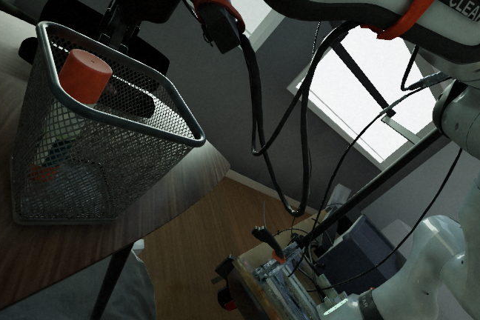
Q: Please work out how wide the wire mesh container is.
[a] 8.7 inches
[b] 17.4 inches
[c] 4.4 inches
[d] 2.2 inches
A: c
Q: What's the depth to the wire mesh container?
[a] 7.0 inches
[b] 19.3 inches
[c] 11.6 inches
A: a
